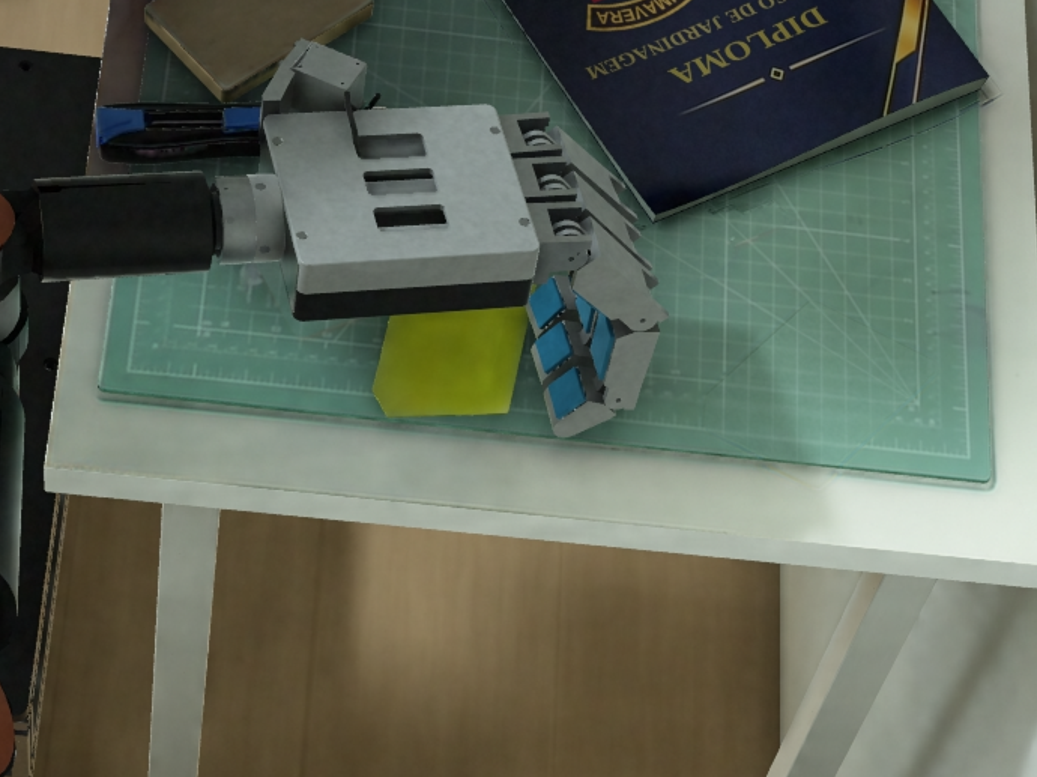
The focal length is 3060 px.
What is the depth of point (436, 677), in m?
2.381
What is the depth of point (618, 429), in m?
1.561
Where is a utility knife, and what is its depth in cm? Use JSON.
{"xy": [126, 143], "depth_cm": 158.3}
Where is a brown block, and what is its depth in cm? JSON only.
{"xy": [229, 51], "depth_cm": 162.6}
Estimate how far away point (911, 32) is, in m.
1.705
